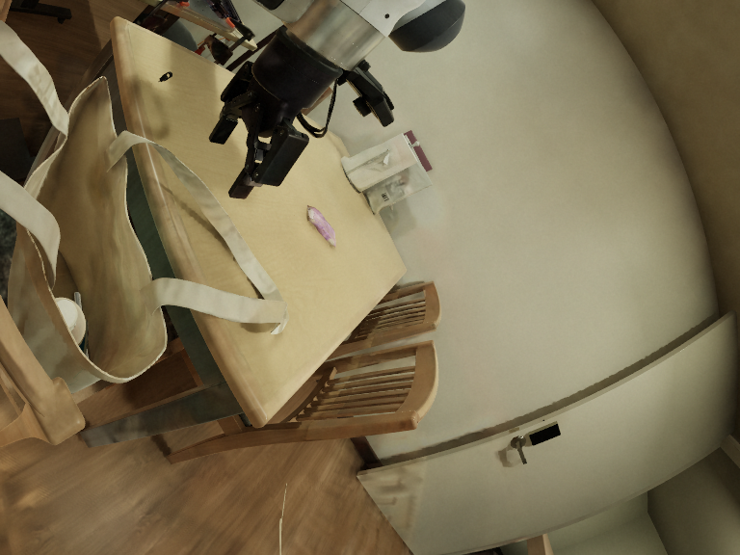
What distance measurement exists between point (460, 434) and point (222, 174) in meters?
1.809

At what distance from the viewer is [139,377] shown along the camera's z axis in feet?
3.038

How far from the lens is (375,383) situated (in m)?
0.925

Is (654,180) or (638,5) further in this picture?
(654,180)

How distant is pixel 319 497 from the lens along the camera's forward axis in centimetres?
142.7

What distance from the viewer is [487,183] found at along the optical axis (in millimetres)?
1501

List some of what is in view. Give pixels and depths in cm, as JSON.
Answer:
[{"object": "purple packet", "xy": [326, 227], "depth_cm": 84.6}, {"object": "chair", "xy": [383, 329], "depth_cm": 135.3}, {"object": "bag", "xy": [93, 254], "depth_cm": 40.7}]

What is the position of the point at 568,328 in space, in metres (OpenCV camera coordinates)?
(1.014, 0.259, 1.518)

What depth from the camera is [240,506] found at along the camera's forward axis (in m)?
1.021

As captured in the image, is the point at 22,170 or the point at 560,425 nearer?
the point at 22,170

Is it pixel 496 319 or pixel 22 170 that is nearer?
pixel 22 170

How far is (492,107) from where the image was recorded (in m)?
1.421

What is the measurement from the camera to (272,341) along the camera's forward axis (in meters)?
0.492

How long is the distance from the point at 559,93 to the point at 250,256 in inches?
64.57

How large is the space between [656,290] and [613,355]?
1.402ft

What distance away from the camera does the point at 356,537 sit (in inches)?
58.24

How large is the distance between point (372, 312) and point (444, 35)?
1344mm

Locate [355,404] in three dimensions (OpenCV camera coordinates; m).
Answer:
(-0.038, 0.319, 0.811)
